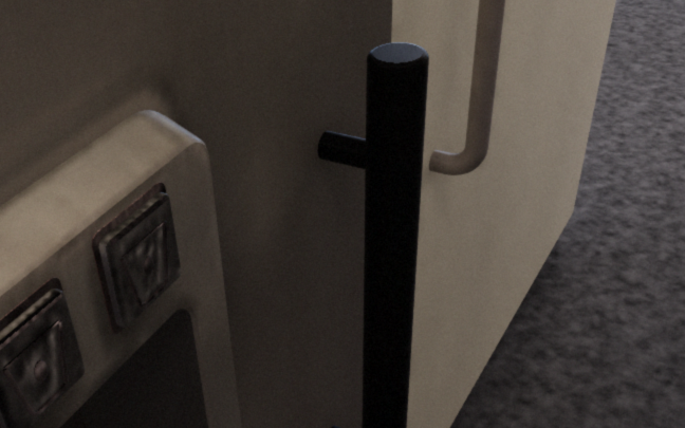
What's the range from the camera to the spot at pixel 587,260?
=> Approx. 799 mm.
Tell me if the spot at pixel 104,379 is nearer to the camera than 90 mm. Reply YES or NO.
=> NO.
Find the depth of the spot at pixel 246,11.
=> Approx. 185 mm.
